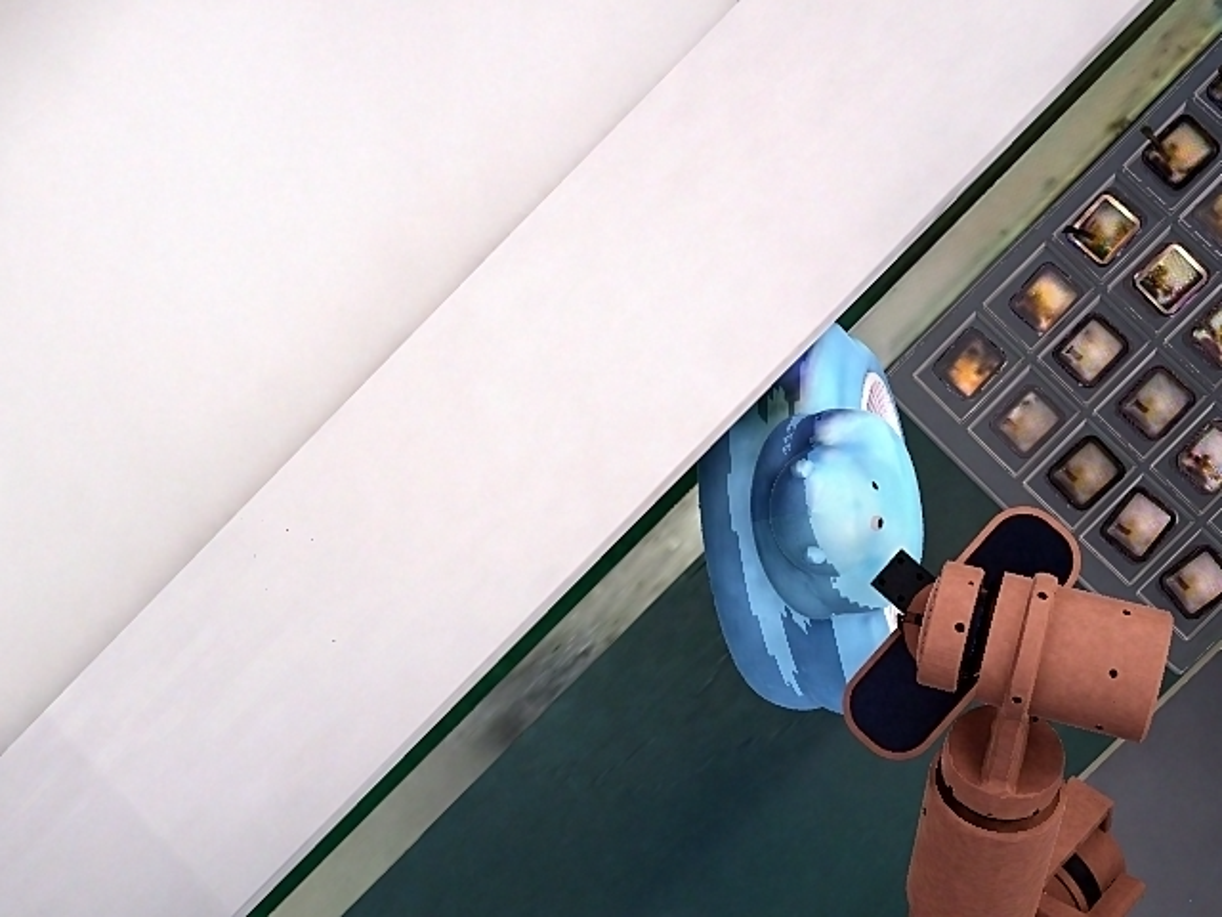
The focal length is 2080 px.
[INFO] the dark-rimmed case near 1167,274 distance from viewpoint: 4.9 ft.
